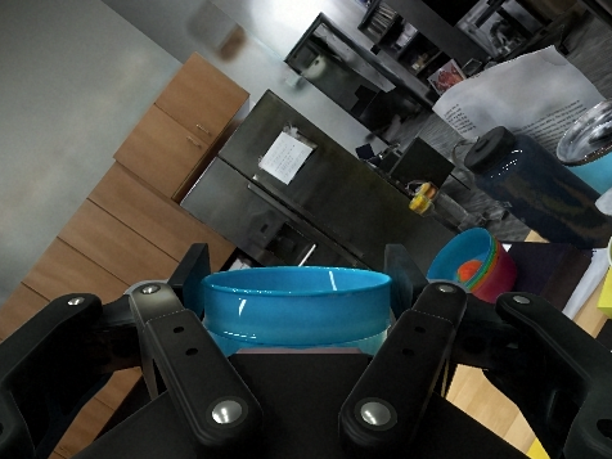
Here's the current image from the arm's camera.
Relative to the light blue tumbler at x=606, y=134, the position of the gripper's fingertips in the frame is lower.
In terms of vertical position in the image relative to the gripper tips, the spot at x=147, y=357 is further down.
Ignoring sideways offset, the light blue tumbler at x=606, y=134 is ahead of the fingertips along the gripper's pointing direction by 0.234 m.
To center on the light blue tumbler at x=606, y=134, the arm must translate right.
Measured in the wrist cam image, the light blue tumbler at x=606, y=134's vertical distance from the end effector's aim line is 0.027 m up.
